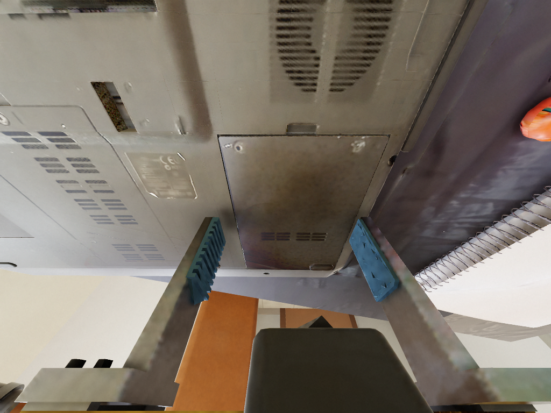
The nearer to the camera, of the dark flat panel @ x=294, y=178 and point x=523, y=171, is the dark flat panel @ x=294, y=178.
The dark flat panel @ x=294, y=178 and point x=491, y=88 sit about 13.5 centimetres from each other.
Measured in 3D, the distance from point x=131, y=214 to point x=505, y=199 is 31.9 centimetres.
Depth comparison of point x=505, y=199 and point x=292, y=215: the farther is point x=505, y=199.
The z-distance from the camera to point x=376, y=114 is 7.6 centimetres.
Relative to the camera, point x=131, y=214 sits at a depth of 11.7 centimetres.
